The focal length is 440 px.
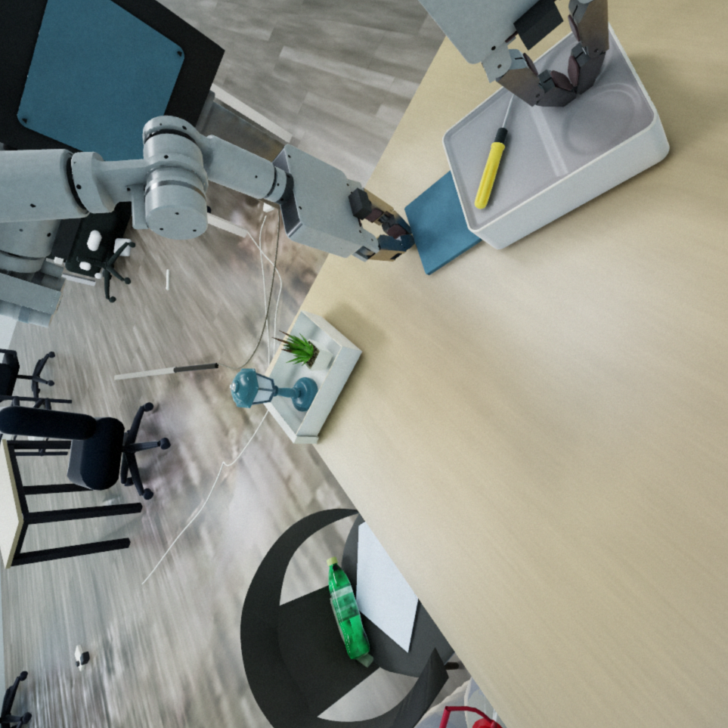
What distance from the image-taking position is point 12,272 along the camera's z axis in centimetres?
78.9

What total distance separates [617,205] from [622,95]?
13.5cm

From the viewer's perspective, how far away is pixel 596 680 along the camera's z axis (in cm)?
55.4

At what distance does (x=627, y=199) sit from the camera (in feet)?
1.970

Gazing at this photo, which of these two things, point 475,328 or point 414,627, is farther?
point 414,627

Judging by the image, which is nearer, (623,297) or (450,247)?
(623,297)

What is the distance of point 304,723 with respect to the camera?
1087 millimetres

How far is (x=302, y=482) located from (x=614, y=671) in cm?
168.5

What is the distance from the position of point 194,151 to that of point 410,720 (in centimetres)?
118.9

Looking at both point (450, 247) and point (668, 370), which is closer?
point (668, 370)

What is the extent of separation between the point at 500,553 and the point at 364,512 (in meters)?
0.275

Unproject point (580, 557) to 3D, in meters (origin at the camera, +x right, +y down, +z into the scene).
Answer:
(0.287, 0.255, 0.584)

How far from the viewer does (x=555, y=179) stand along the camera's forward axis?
0.589 metres

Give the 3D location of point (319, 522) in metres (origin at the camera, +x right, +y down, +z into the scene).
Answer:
(-0.130, 0.465, 1.303)

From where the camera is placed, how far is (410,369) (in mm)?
815

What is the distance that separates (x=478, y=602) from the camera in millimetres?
670

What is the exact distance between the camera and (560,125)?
0.591 metres
